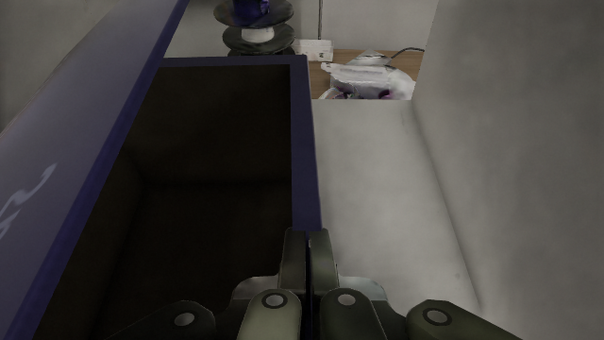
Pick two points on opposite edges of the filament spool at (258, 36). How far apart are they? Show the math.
Physical size ≈ 19.7 cm
Edges: (225, 43), (293, 29)
Size in the image = √((293 − 225)² + (43 − 29)²) = 69 px
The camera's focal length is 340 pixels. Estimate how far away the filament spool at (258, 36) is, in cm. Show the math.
Depth = focal length × physical size / size in the image = 340 × 19.7 / 69 = 97.1 cm
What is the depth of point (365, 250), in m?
0.228
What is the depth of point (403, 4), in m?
1.065
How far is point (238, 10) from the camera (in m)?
0.869
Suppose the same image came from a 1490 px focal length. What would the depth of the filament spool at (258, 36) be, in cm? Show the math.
Depth = focal length × physical size / size in the image = 1490 × 19.7 / 69 = 425.4 cm
